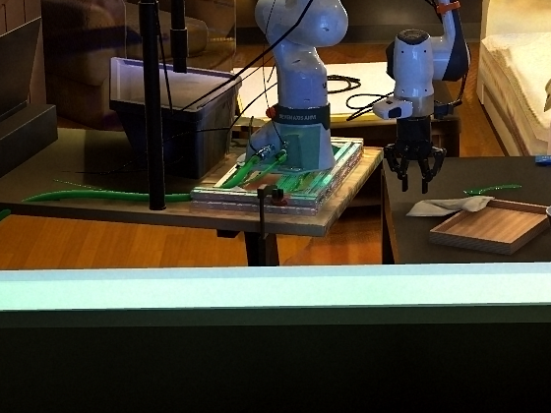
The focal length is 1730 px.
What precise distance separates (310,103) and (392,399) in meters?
1.35

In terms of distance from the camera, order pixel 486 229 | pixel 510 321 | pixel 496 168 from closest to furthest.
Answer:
pixel 510 321, pixel 486 229, pixel 496 168

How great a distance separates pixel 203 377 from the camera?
256.5cm

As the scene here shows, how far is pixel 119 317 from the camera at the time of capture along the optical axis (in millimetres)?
2583

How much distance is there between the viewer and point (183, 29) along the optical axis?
4.19 m

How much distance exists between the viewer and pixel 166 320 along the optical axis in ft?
8.42

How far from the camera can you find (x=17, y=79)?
4122mm

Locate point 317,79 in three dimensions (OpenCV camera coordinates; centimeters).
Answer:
(9.2, -28.0, 381.2)

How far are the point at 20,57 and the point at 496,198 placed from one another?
1.17 metres

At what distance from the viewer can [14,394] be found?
2.58 metres

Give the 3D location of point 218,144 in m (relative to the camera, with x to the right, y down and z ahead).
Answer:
(-0.132, -0.146, 4.050)

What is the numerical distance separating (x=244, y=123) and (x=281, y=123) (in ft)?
1.33

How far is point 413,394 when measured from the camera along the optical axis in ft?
8.42

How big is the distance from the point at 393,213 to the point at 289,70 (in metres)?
0.39

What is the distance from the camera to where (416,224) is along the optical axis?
12.239 ft

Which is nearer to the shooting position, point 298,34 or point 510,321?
point 510,321

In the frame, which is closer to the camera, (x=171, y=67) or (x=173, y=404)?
(x=173, y=404)
